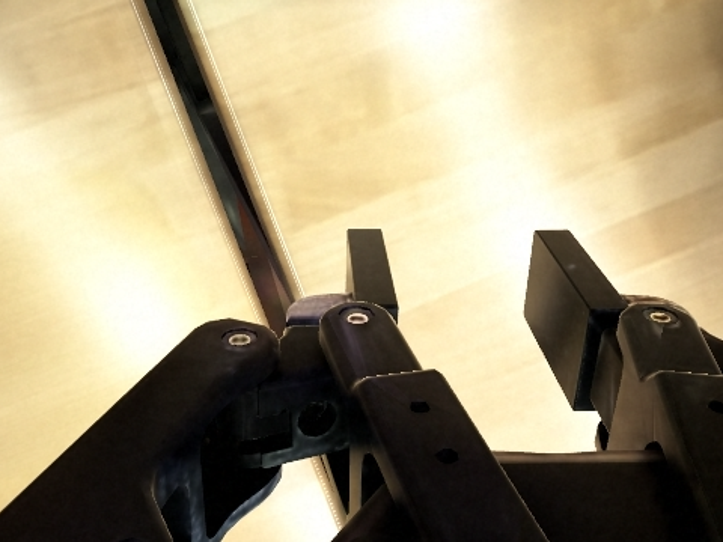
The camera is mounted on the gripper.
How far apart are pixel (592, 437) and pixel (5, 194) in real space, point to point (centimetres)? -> 28.4 centimetres.
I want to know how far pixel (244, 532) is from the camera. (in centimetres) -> 34.6 centimetres.
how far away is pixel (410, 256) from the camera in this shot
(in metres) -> 0.311 metres.
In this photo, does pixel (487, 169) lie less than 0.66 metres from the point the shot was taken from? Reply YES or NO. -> YES.
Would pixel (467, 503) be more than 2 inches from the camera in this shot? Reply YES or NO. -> YES.
